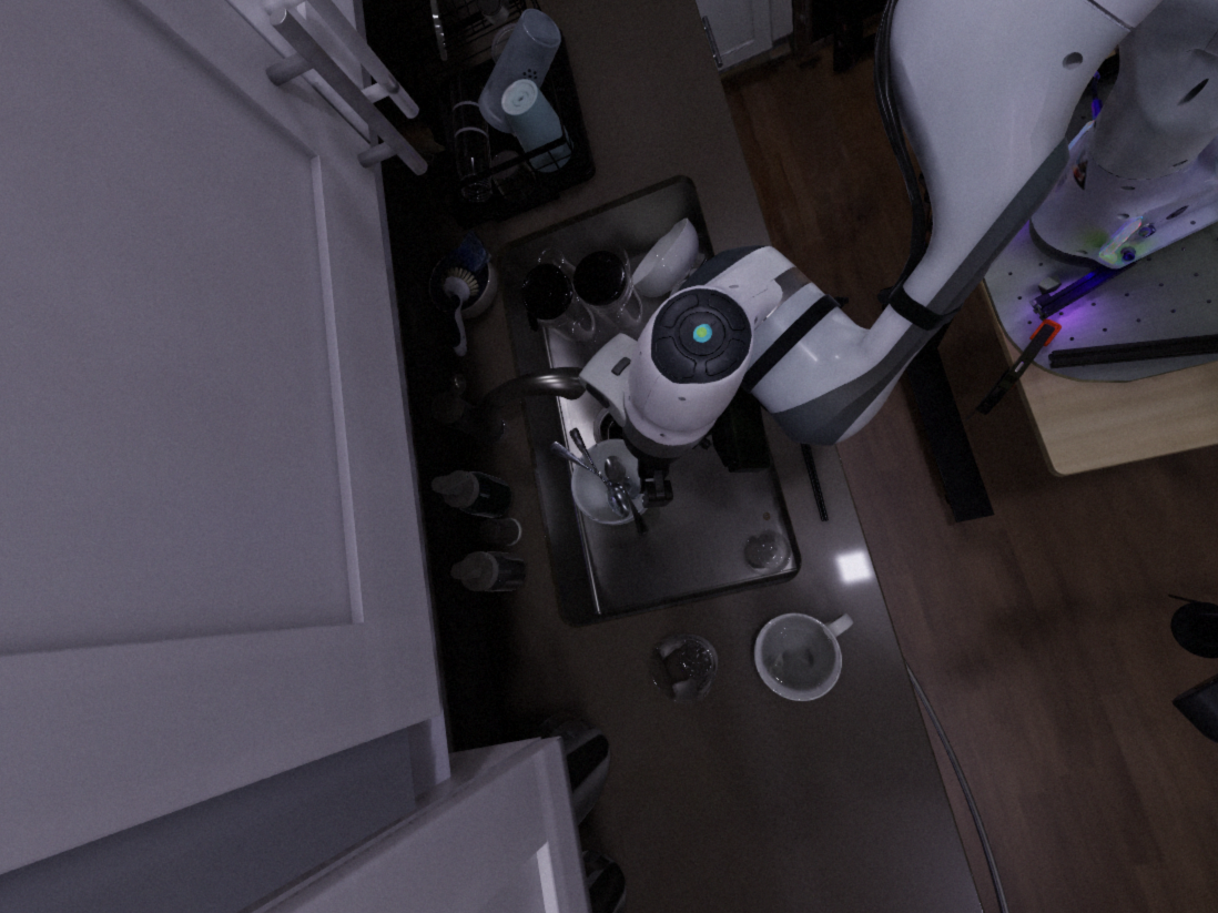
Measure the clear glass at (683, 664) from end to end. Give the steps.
Actual size ≈ 8.9 cm
Edges: (683, 633), (683, 704)
Apparent size = 704 - 633 = 71 px
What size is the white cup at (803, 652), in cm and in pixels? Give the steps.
Actual size ≈ 11.3 cm
Edges: (803, 614), (803, 701)
Apparent size = 701 - 614 = 87 px
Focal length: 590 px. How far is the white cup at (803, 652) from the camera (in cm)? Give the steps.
Distance from the camera = focal length × actual size / apparent size = 590 × 11.3 / 87 = 76.6 cm
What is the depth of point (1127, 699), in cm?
144.6
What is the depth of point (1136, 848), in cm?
139.0
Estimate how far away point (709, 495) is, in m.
1.110
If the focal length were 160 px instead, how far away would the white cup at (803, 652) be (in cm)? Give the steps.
Distance from the camera = focal length × actual size / apparent size = 160 × 11.3 / 87 = 20.8 cm
